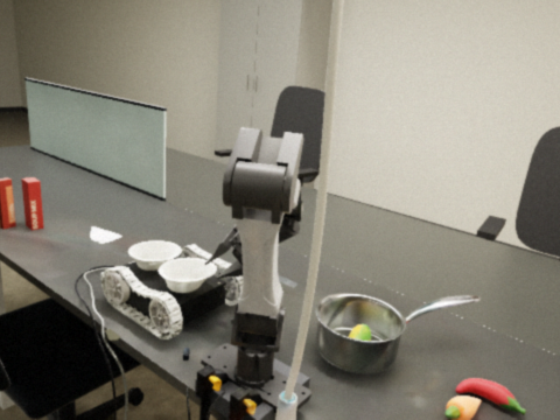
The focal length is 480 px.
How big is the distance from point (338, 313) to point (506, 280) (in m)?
0.622

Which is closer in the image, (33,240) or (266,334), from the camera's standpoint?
(266,334)

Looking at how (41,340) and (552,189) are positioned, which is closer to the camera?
(41,340)

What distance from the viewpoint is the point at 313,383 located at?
878 mm

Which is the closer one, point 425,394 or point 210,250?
point 425,394

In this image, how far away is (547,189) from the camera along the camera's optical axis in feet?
6.813

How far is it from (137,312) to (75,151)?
133.5 centimetres

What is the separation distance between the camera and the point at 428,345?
3.364ft

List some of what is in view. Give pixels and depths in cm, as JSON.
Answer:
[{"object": "silver pan", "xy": [365, 355], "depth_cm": 89.3}, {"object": "red box", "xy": [33, 193], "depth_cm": 140.6}, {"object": "white paper", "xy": [112, 236], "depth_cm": 143.8}, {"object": "white bowl", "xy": [173, 272], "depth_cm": 106.0}, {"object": "red carton", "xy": [6, 189], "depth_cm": 140.1}]

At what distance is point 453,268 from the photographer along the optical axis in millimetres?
1423

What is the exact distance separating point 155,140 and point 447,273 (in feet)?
3.622

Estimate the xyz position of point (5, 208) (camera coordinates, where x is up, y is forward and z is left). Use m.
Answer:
(0.005, 1.412, 0.813)

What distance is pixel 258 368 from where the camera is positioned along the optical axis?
781mm

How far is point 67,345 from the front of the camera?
52.76 inches

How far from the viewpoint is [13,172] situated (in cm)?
199.6

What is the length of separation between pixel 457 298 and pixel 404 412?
0.999 ft

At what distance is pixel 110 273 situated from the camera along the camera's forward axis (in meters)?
1.055

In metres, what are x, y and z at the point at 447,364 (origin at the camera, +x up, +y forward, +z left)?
(-0.313, 0.967, -0.339)
